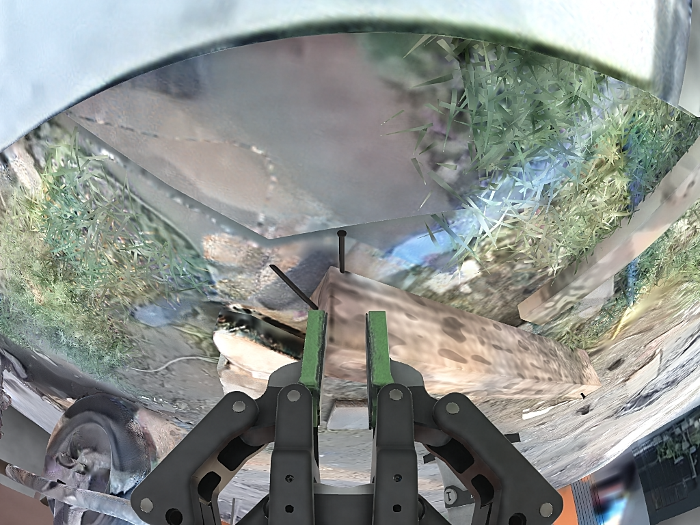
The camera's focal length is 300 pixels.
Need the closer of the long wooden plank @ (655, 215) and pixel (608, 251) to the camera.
The long wooden plank @ (655, 215)
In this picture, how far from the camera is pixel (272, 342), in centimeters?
Around 22.1 centimeters
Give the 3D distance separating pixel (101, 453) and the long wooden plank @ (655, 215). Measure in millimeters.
Around 785 millimeters
